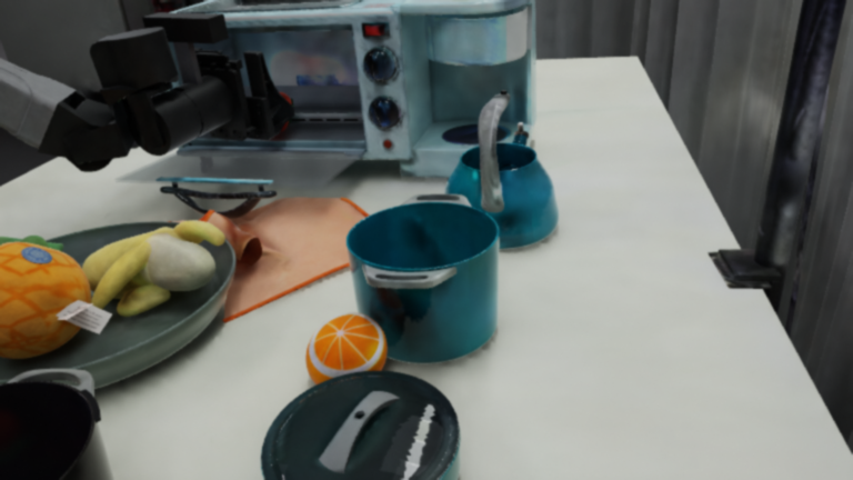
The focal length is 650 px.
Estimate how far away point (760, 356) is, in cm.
45.6
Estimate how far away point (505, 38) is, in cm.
71.5
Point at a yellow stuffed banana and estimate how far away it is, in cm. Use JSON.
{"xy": [163, 262], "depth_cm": 53.2}
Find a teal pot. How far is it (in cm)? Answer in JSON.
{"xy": [422, 316], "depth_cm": 45.0}
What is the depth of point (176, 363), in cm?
49.7
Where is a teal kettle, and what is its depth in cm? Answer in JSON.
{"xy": [519, 181], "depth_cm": 61.1}
